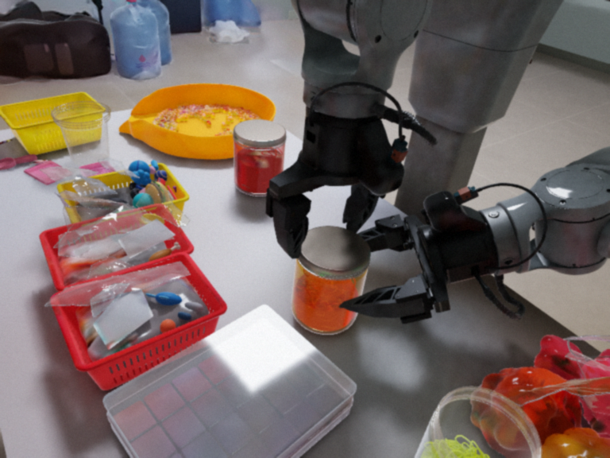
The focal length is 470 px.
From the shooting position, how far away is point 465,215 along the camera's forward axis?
489 millimetres

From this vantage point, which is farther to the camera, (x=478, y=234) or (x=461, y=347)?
(x=461, y=347)

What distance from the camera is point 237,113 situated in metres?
1.022

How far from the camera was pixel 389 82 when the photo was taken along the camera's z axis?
0.404m

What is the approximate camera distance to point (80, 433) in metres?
0.435

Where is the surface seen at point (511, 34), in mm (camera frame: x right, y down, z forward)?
(290, -272, 662)

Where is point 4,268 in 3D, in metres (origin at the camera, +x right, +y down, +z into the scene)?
(-0.380, 0.050, 0.598)

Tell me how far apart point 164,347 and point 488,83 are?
1.924 feet

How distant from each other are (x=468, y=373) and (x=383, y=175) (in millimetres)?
265

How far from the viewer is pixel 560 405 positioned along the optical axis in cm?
41.6

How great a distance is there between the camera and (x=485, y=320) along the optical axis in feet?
1.959

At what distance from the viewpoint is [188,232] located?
0.689m

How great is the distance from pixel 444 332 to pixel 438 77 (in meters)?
0.411

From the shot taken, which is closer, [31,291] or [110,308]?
[110,308]

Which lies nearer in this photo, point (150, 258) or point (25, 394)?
point (25, 394)

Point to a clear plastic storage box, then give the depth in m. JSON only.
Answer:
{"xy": [265, 368], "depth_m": 0.458}

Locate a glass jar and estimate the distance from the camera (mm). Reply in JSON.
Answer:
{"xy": [268, 165], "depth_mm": 747}

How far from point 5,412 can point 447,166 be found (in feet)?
2.334

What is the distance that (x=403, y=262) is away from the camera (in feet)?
2.215
